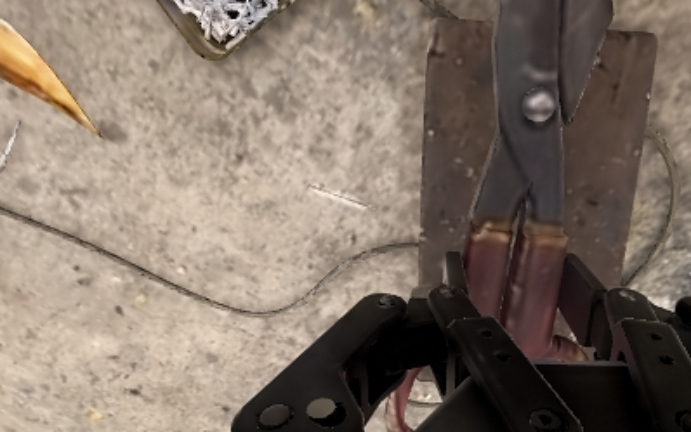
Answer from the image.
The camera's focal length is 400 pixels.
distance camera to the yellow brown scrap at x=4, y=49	0.29 m.
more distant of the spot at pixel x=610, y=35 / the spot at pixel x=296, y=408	The spot at pixel x=610, y=35.
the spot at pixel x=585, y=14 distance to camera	0.11 m.
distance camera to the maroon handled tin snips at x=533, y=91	0.12 m.
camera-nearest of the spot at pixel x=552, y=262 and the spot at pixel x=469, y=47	The spot at pixel x=552, y=262.
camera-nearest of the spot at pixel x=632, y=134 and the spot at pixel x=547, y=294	The spot at pixel x=547, y=294.
